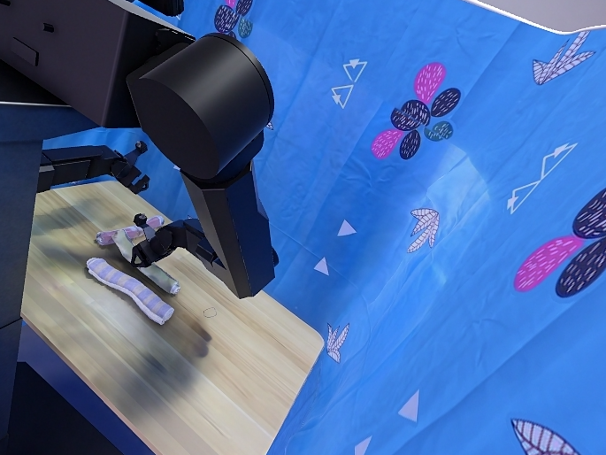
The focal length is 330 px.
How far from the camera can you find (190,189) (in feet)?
1.387

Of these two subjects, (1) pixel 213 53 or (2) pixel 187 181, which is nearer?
(1) pixel 213 53

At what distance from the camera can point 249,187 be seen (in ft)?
1.392

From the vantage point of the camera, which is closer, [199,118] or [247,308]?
[199,118]

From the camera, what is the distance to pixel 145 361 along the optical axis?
2.329 ft

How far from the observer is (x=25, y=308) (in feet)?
2.160

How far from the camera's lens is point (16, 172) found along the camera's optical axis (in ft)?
1.074

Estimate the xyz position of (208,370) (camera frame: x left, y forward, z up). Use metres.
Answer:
(0.238, 0.777, -0.347)

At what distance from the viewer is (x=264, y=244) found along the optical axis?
21.75 inches

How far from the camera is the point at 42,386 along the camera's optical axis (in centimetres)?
96.9

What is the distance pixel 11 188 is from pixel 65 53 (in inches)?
6.33

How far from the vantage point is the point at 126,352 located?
702mm

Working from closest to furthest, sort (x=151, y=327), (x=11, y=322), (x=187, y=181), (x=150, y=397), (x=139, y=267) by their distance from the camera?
1. (x=187, y=181)
2. (x=11, y=322)
3. (x=150, y=397)
4. (x=151, y=327)
5. (x=139, y=267)

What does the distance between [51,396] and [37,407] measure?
0.047 metres

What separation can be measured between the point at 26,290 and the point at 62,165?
305 mm

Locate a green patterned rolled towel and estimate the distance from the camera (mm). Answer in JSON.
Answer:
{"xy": [156, 273], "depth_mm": 899}

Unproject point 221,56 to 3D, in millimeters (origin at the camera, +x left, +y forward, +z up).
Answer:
(83, 313, 168)

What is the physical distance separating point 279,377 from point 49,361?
107.7 centimetres
